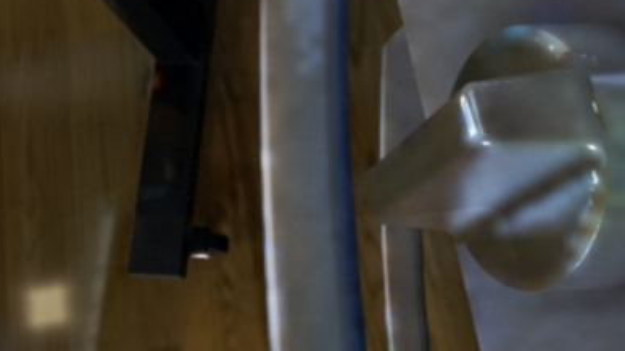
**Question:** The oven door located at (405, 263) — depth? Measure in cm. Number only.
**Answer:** 50.5

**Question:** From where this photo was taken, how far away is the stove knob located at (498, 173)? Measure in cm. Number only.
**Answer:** 12.5

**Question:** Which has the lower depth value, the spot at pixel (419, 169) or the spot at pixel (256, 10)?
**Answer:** spot at pixel (419, 169)

